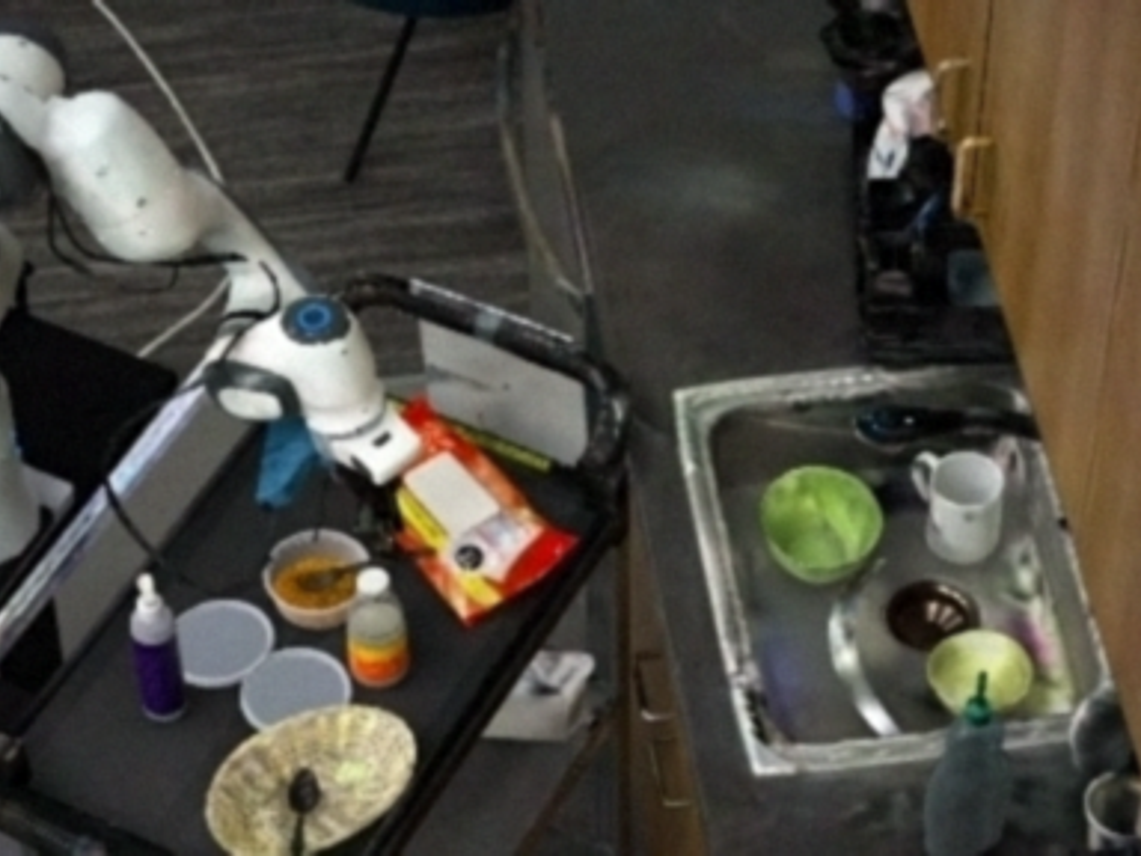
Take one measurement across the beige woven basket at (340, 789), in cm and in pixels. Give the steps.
Physical size ≈ 23.6 cm
Edge pixels: (211, 831), (409, 731)
Size in pixels = √((409 − 211)² + (831 − 731)²) = 222 px
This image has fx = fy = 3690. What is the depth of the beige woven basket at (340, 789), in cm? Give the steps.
Depth = focal length × physical size / size in pixels = 3690 × 23.6 / 222 = 392.3 cm
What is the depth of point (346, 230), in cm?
557.3
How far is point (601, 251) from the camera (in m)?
4.346
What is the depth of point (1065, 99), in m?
3.214
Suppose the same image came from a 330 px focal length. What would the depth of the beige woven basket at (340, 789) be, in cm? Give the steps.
Depth = focal length × physical size / size in pixels = 330 × 23.6 / 222 = 35.1 cm
